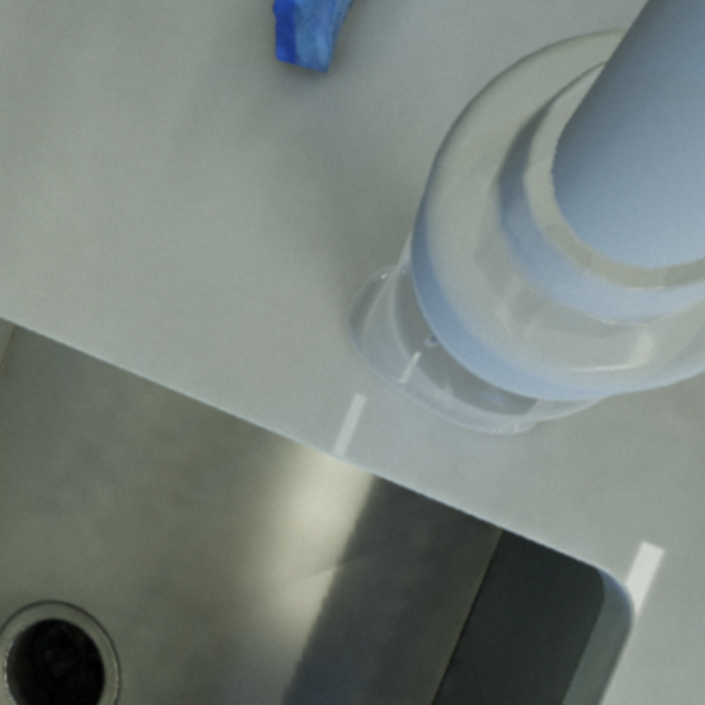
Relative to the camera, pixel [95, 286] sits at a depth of 19.1 centimetres.
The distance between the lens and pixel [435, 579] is 32.5 centimetres.
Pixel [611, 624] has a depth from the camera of 17.4 centimetres.
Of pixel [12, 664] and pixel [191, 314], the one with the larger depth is pixel [12, 664].
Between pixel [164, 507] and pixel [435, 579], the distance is 21.2 centimetres.
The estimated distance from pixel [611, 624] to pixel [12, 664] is 45.1 centimetres.
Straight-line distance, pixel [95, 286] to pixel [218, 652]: 29.3 centimetres.
